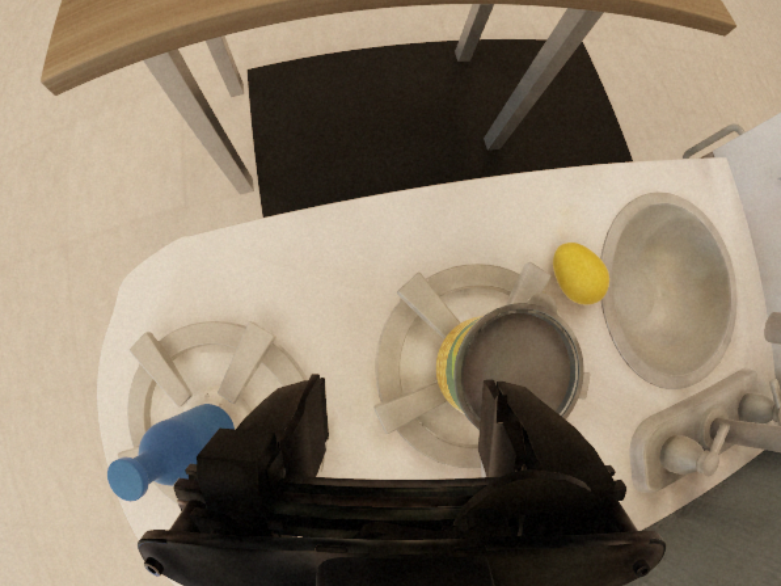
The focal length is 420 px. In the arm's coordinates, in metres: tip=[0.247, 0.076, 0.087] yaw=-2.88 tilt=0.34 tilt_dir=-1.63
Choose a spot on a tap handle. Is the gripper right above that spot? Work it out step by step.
Tap handle: at (685, 451)
Where the gripper would land: (380, 378)
Gap right in the picture: about 0.209 m
Gap up in the picture: about -0.061 m
Picture right, in the arm's axes = (cos(yaw), sin(yaw)) = (cos(-2.88), sin(-2.88)) = (-0.966, -0.259)
Picture up, in the arm's axes = (-sin(yaw), cos(yaw)) = (0.259, -0.966)
Move = gap right * picture right + gap up * picture up = 0.209 * (-0.966, -0.259) + (-0.061) * (0.259, -0.966) = (-0.218, 0.005) m
New position = tip + move = (0.247, 0.076) + (-0.218, 0.005) = (0.029, 0.081) m
Distance to move = sqrt((-0.218)^2 + 0.005^2) = 0.218 m
Lined up (within 0.02 m)? 0.218 >= 0.02, so no
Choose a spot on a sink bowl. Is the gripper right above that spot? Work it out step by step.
Sink bowl: at (693, 325)
Where the gripper would land: (380, 378)
Gap right in the picture: about 0.286 m
Gap up in the picture: about 0.029 m
Picture right, in the arm's axes = (cos(yaw), sin(yaw)) = (cos(-2.88), sin(-2.88)) = (-0.966, -0.259)
Picture up, in the arm's axes = (-sin(yaw), cos(yaw)) = (0.259, -0.966)
Move = gap right * picture right + gap up * picture up = 0.286 * (-0.966, -0.259) + 0.029 * (0.259, -0.966) = (-0.269, -0.102) m
New position = tip + move = (0.247, 0.076) + (-0.269, -0.102) = (-0.022, -0.026) m
Distance to move = sqrt((-0.269)^2 + (-0.102)^2) = 0.288 m
Lined up (within 0.02 m)? 0.288 >= 0.02, so no
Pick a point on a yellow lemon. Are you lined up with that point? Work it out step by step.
Yellow lemon: at (586, 268)
Where the gripper would land: (380, 378)
Gap right in the picture: about 0.126 m
Gap up in the picture: about 0.066 m
Picture right, in the arm's axes = (cos(yaw), sin(yaw)) = (cos(-2.88), sin(-2.88)) = (-0.966, -0.259)
Picture up, in the arm's axes = (-sin(yaw), cos(yaw)) = (0.259, -0.966)
Move = gap right * picture right + gap up * picture up = 0.126 * (-0.966, -0.259) + 0.066 * (0.259, -0.966) = (-0.105, -0.096) m
New position = tip + move = (0.247, 0.076) + (-0.105, -0.096) = (0.142, -0.020) m
Distance to move = sqrt((-0.105)^2 + (-0.096)^2) = 0.142 m
Lined up (within 0.02 m)? 0.142 >= 0.02, so no
